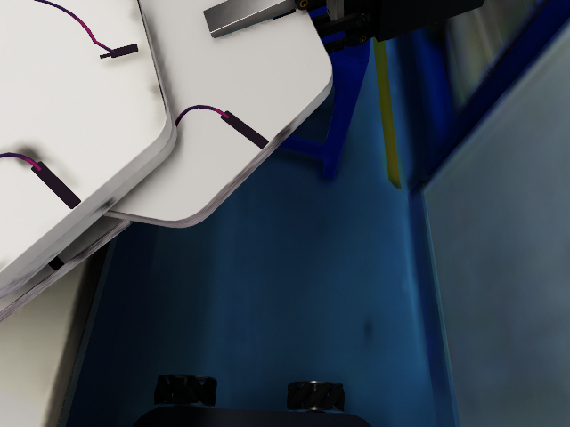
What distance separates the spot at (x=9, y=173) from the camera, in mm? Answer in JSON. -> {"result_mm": 245}
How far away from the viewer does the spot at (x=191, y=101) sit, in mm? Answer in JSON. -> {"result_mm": 290}
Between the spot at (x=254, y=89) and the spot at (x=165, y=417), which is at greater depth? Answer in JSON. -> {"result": "spot at (x=165, y=417)"}
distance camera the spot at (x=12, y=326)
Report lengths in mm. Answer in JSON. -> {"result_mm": 363}
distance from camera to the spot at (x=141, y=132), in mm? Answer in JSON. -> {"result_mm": 253}
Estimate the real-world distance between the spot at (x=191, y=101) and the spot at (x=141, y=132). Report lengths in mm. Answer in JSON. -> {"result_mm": 52}
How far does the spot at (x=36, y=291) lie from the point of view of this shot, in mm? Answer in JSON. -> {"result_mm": 276}
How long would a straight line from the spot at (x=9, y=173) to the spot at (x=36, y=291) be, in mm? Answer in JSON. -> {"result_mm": 80}
